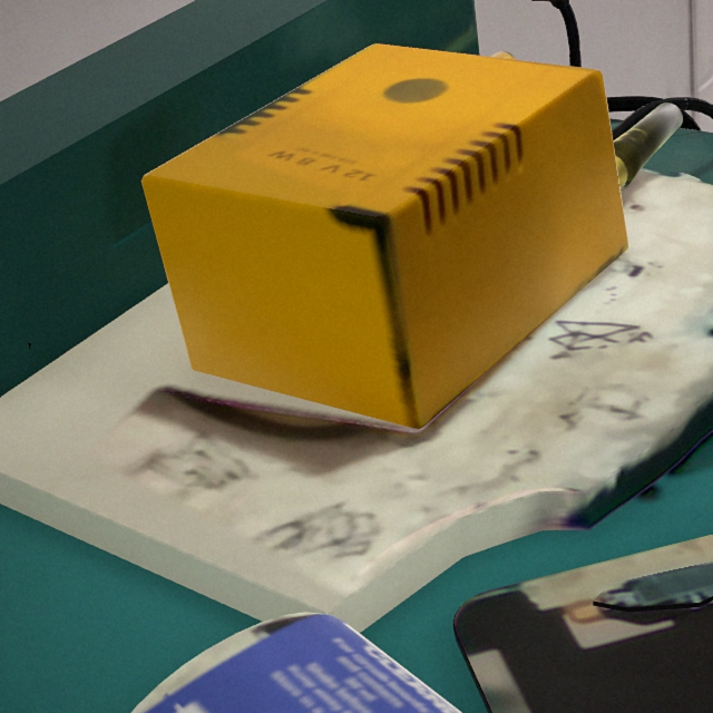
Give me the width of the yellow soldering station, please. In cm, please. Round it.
10 cm
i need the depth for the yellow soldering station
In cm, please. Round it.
31 cm
